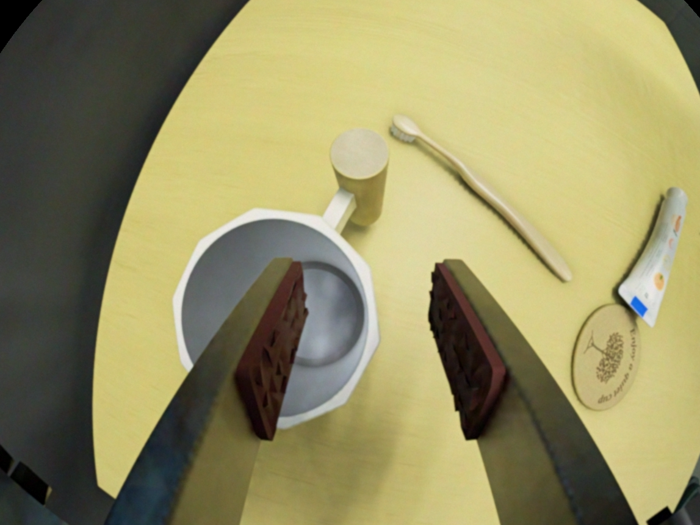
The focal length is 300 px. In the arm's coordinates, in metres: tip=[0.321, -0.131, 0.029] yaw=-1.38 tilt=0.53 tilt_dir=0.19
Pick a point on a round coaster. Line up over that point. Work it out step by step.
Round coaster: at (605, 376)
Where the gripper would land: (366, 295)
Gap right in the image ≈ 0.216 m
Gap up in the image ≈ -0.067 m
Image right, in the arm's axes = (cos(yaw), sin(yaw)) = (cos(-1.38), sin(-1.38)) = (0.190, -0.982)
Image up, in the arm's axes = (-sin(yaw), cos(yaw)) = (0.982, 0.190)
Move = gap right * image right + gap up * image up = 0.216 * (0.190, -0.982) + (-0.067) * (0.982, 0.190) = (-0.025, -0.225) m
New position = tip + move = (0.321, -0.131) + (-0.025, -0.225) = (0.296, -0.356) m
Length of the move = sqrt((-0.025)^2 + (-0.225)^2) = 0.226 m
Lined up before the move (within 0.02 m)? 0.226 >= 0.02, so no
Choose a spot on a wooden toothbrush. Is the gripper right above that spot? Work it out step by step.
Wooden toothbrush: at (544, 247)
Where the gripper would land: (366, 295)
Gap right in the image ≈ 0.137 m
Gap up in the image ≈ 0.042 m
Image right, in the arm's axes = (cos(yaw), sin(yaw)) = (cos(-1.38), sin(-1.38)) = (0.190, -0.982)
Image up, in the arm's axes = (-sin(yaw), cos(yaw)) = (0.982, 0.190)
Move = gap right * image right + gap up * image up = 0.137 * (0.190, -0.982) + 0.042 * (0.982, 0.190) = (0.067, -0.127) m
New position = tip + move = (0.321, -0.131) + (0.067, -0.127) = (0.388, -0.258) m
Length of the move = sqrt(0.067^2 + (-0.127)^2) = 0.144 m
Lined up (within 0.02 m)? 0.144 >= 0.02, so no
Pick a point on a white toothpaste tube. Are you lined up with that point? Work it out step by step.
White toothpaste tube: at (649, 287)
Where the gripper would land: (366, 295)
Gap right in the image ≈ 0.256 m
Gap up in the image ≈ 0.012 m
Image right, in the arm's axes = (cos(yaw), sin(yaw)) = (cos(-1.38), sin(-1.38)) = (0.190, -0.982)
Image up, in the arm's axes = (-sin(yaw), cos(yaw)) = (0.982, 0.190)
Move = gap right * image right + gap up * image up = 0.256 * (0.190, -0.982) + 0.012 * (0.982, 0.190) = (0.060, -0.249) m
New position = tip + move = (0.321, -0.131) + (0.060, -0.249) = (0.381, -0.380) m
Length of the move = sqrt(0.060^2 + (-0.249)^2) = 0.256 m
Lined up (within 0.02 m)? 0.256 >= 0.02, so no
